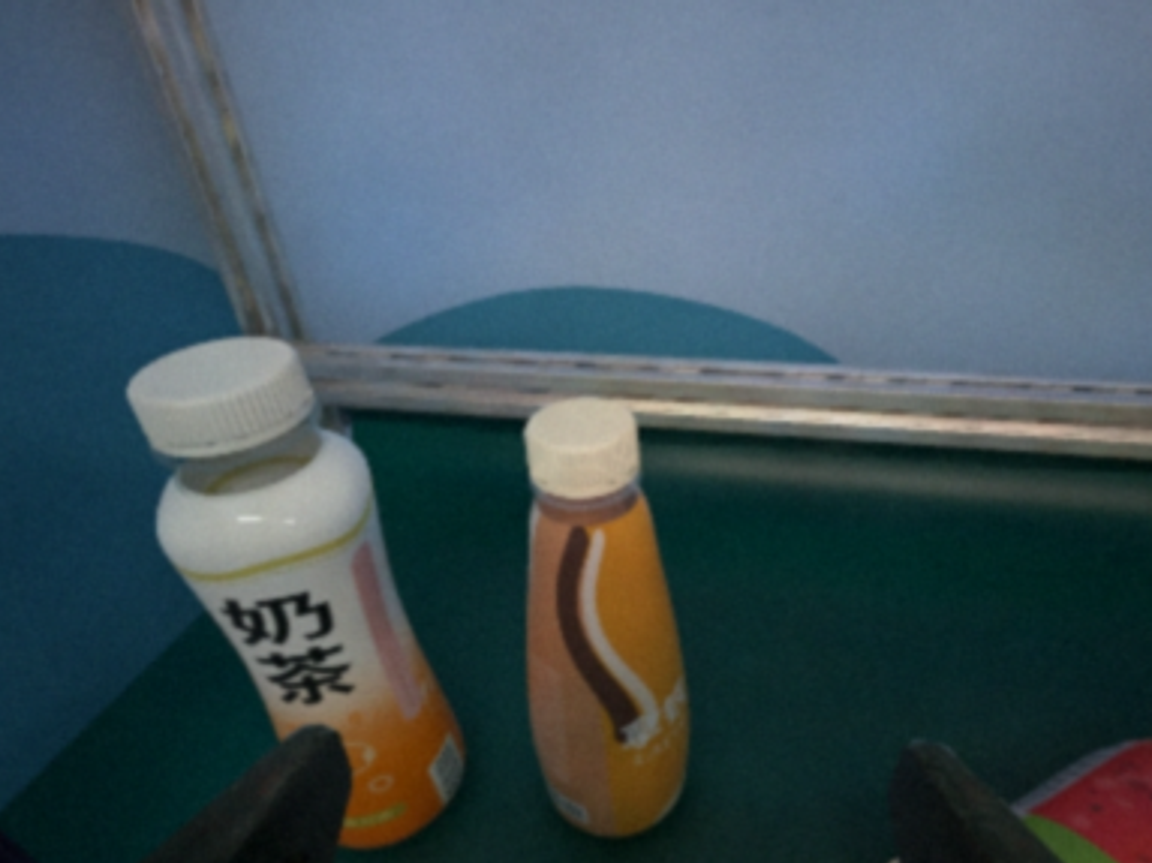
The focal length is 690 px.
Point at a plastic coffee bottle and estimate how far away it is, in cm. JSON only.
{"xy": [609, 635], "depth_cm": 19.9}
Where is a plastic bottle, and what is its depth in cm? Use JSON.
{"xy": [311, 611], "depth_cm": 19.2}
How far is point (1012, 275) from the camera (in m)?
0.357
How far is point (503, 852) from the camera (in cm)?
25.1
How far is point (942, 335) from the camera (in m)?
0.381
